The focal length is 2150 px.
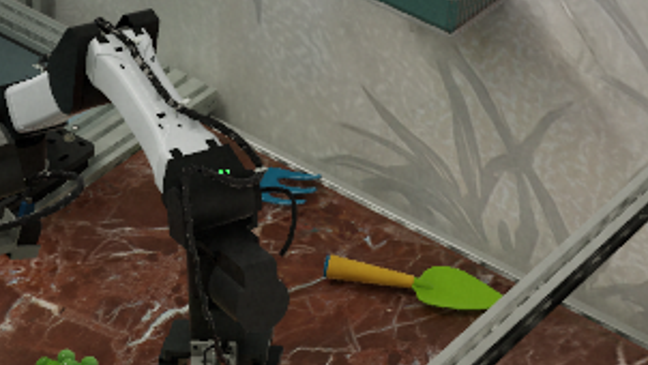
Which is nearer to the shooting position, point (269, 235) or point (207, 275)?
point (207, 275)

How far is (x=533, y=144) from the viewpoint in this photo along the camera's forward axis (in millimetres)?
2492

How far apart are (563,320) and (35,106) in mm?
645

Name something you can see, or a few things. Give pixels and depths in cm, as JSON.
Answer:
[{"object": "spatula", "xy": [453, 282], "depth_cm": 249.5}]

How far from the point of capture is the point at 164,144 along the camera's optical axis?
207.3 cm

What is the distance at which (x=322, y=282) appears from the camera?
97.94 inches

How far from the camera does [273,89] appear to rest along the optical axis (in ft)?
8.917

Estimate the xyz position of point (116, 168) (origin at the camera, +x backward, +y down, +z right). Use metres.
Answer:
(-2.635, -0.017, -0.253)

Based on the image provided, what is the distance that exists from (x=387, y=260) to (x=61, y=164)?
16.10 inches

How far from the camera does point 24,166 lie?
2.525 metres

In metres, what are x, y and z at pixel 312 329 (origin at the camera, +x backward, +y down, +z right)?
(-2.420, 0.166, -0.013)

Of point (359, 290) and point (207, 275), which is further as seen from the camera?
point (359, 290)

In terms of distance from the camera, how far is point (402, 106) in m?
2.593

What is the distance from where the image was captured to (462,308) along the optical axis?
245.2 centimetres

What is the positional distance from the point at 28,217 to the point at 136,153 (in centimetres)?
59.8

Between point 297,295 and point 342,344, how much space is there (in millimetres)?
96

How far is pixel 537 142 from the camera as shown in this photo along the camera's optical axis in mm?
2486
